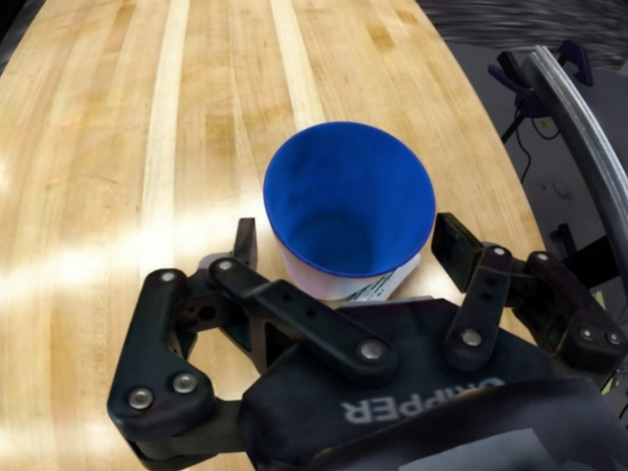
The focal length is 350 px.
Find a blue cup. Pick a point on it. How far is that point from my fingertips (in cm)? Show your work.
Where the fingertips would meet: pixel (343, 221), depth ~ 16.9 cm
Blue cup: pixel (326, 190), depth ~ 22.4 cm
Ahead = object depth - fingertip depth = 22.4 - 16.9 = 5.5 cm
Right of the fingertips ~ -0.1 cm
Down from the fingertips ~ -1.9 cm
Total distance = sqrt(ahead**2 + right**2 + down**2) = sqrt(5.5**2 + (-0.1)**2 + (-1.9)**2) = 5.8 cm
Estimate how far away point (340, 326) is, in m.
0.077
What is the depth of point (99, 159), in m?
0.282
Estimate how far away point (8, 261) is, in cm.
24.0
